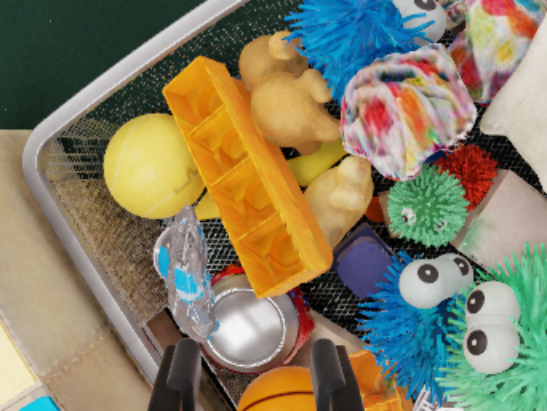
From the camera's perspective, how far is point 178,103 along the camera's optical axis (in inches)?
12.02

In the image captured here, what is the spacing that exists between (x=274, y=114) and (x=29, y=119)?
6.99 inches

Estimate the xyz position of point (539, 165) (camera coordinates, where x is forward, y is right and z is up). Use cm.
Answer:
(26.2, 13.1, 2.3)

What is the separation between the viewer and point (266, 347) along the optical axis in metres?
0.305

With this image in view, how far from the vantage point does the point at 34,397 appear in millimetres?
211

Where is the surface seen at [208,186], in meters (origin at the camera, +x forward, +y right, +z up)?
(0.283, -0.032, 0.010)

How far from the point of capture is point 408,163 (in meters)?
0.253

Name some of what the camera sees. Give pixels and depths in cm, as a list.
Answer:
- colourful crumpled wrapper (383, 107): 25.2 cm
- crushed clear plastic bottle (183, 283): 26.6 cm
- tan animal toy (298, 114): 28.1 cm

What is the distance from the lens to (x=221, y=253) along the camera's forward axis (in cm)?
34.8

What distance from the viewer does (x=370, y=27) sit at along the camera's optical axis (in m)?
0.258

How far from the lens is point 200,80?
309 millimetres

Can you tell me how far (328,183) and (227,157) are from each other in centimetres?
5.6

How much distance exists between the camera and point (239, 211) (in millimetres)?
292
